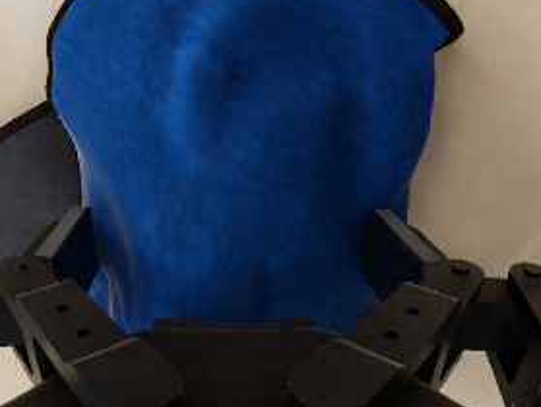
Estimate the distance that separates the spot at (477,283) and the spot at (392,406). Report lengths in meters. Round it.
~0.04 metres

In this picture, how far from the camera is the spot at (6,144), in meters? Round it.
~0.16 metres

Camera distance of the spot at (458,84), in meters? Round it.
~0.17 metres

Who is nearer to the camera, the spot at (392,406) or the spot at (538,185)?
The spot at (392,406)

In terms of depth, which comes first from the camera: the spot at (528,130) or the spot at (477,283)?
The spot at (477,283)

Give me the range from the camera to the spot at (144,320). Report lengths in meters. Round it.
~0.11 metres

